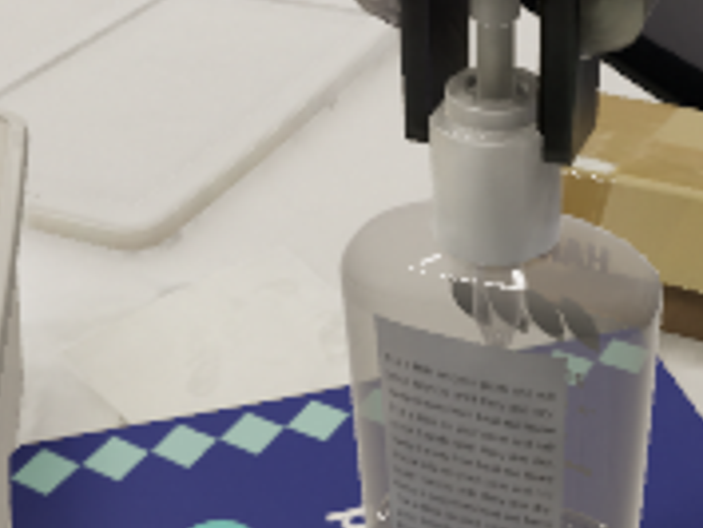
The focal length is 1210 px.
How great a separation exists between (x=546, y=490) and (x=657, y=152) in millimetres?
329

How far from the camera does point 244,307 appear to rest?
0.57m

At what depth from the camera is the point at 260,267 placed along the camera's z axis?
60.2cm

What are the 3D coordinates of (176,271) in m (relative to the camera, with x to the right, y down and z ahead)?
(-0.086, 0.004, 0.607)

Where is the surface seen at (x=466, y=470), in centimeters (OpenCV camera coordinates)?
(2.7, 4.8, 27.9)

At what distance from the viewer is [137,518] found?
0.40 metres

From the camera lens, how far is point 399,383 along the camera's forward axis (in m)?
0.27

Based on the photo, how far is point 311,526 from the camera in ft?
1.29

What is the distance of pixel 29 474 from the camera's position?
0.42 meters

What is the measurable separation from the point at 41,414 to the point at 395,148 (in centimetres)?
27.8

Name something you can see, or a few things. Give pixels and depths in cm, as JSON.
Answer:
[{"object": "sanitizer bottle", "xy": [474, 430], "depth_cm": 27.0}]

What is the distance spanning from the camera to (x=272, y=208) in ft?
2.15

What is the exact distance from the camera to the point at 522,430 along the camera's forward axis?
0.26 metres
